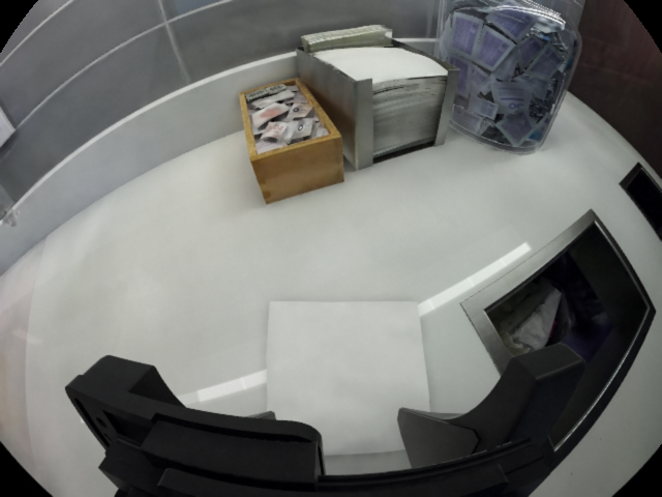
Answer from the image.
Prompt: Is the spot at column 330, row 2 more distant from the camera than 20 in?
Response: No.

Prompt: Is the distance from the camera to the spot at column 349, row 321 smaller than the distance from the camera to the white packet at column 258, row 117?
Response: Yes.

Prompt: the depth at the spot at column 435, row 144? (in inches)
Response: The camera is 12 in from the spot at column 435, row 144.

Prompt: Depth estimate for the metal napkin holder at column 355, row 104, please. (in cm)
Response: Its depth is about 22 cm.

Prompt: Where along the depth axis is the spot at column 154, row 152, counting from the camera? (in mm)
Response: Maybe 325 mm.

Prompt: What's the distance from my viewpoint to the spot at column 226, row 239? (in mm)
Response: That's 256 mm.

